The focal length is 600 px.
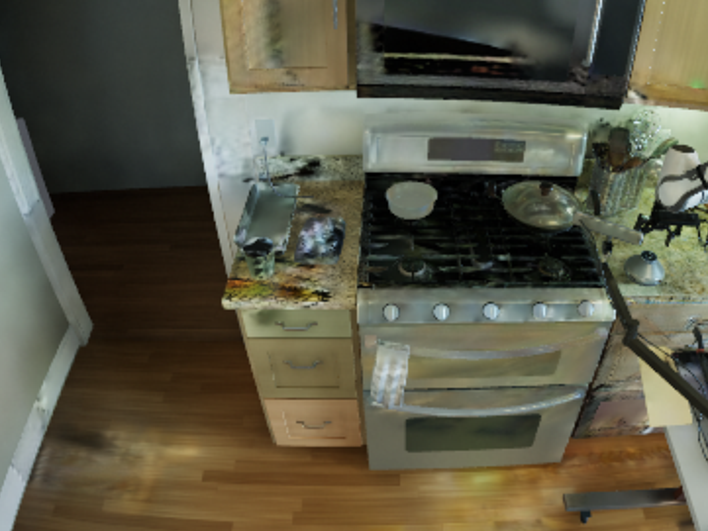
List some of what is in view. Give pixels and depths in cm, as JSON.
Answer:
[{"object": "oven door", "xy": [457, 355], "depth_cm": 165.9}, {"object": "stove grate", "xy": [365, 267], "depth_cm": 179.8}, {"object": "drawer", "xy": [322, 418], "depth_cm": 214.3}, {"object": "microwave door", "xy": [418, 0], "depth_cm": 141.4}]

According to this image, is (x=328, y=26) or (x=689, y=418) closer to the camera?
(x=689, y=418)

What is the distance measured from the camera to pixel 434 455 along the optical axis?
84.66 inches

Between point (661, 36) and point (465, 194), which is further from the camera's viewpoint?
point (465, 194)

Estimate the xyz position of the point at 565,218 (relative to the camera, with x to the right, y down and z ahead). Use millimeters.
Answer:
(663, -152, 1808)

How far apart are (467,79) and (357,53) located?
0.301m

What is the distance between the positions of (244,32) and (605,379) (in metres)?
1.618

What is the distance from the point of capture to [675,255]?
1.816 metres

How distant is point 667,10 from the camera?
142.5 cm

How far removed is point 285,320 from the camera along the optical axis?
1.812m

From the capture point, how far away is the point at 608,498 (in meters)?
2.000

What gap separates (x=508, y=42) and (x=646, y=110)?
2.538 feet

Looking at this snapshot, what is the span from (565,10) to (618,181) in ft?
2.382

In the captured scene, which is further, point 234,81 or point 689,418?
point 234,81

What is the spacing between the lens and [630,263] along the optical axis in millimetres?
1718

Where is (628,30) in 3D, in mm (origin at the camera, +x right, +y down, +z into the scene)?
(712, -640, 1404)

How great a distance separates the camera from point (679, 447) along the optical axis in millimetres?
1288

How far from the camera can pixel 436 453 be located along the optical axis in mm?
2141
